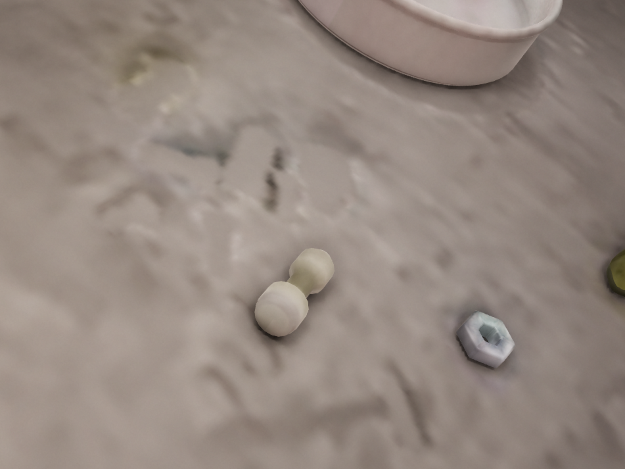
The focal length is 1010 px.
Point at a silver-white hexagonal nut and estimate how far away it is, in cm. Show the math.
Location: (476, 329)
Endpoints: (465, 320), (506, 358)
Apparent span = √((506 - 465)² + (358 - 320)²) = 56 px
True span ≈ 1.4 cm
Distance from the camera = focal length × true span / apparent span = 1010 × 1.4 / 56 = 25.2 cm
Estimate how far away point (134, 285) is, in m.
0.24
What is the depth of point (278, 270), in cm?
26.4
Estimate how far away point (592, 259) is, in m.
0.31
